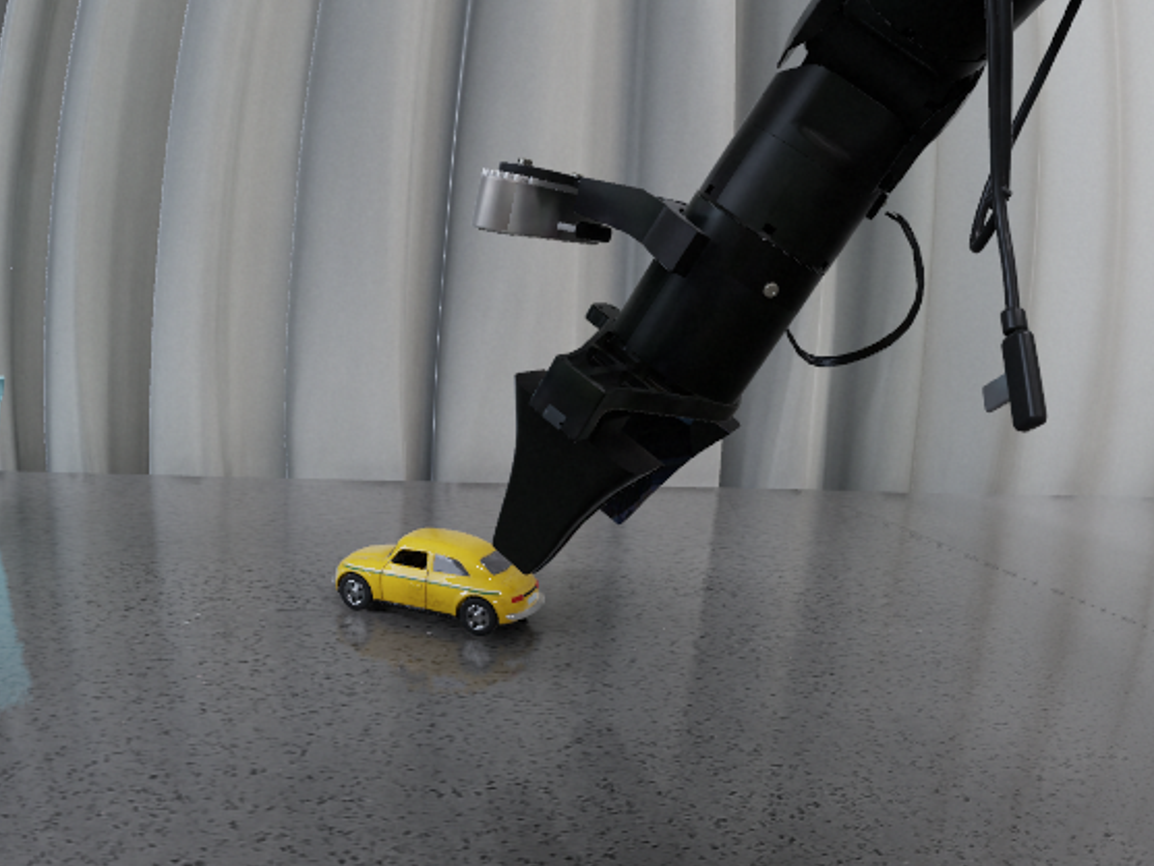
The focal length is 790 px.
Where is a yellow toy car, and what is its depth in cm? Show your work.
Pixel: (405, 579)
Endpoints: (346, 558), (544, 599)
Span in pixels = sqrt((544 - 346)^2 + (599 - 558)^2) = 202 px
Actual span: about 10.0 cm
Depth = focal length * actual span / span in pixels = 790 * 10.0 / 202 = 39.1 cm
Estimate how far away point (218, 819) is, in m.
0.19
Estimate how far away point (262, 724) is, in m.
0.25
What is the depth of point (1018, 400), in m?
0.18
